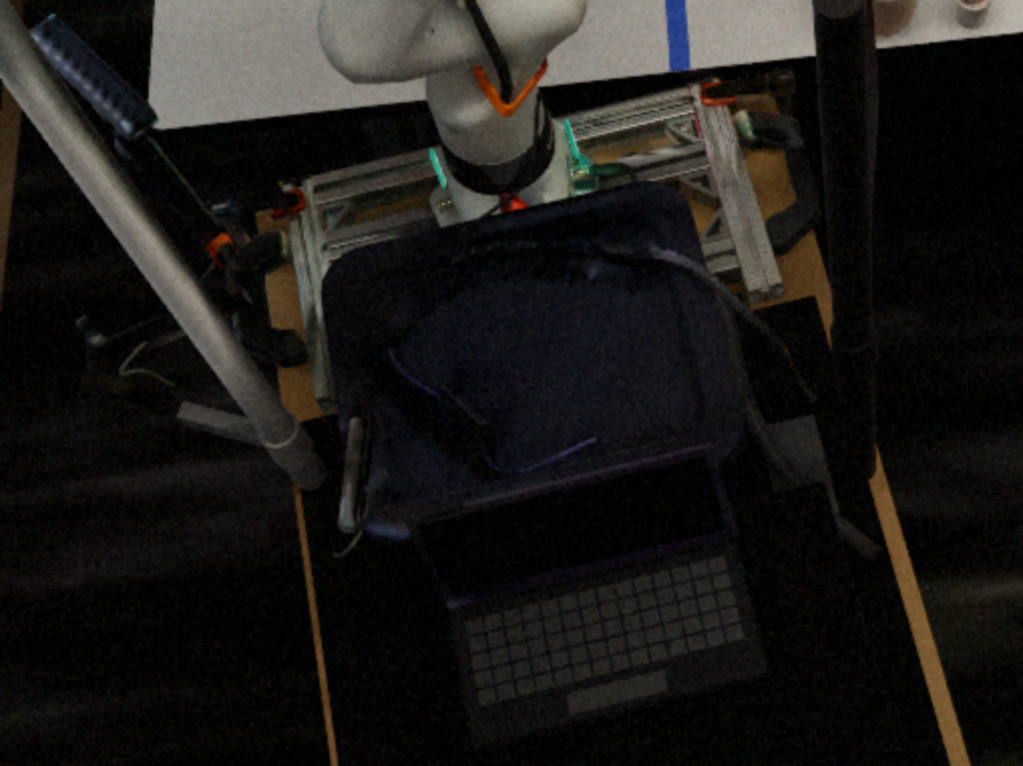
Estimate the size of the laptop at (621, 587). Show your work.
Actual size ~ 26.9 cm
Edges: (452, 631), (739, 557)
Apparent size = sqrt((739 - 452)**2 + (631 - 557)**2) = 296 px
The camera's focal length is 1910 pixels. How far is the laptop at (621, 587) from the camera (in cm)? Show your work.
Distance = focal length * actual size / apparent size = 1910 * 26.9 / 296 = 173.6 cm
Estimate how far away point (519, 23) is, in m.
1.772
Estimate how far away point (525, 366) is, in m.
1.840
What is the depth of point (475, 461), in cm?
179.8
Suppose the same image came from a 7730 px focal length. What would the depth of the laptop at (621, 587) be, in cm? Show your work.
Distance = focal length * actual size / apparent size = 7730 * 26.9 / 296 = 702.5 cm
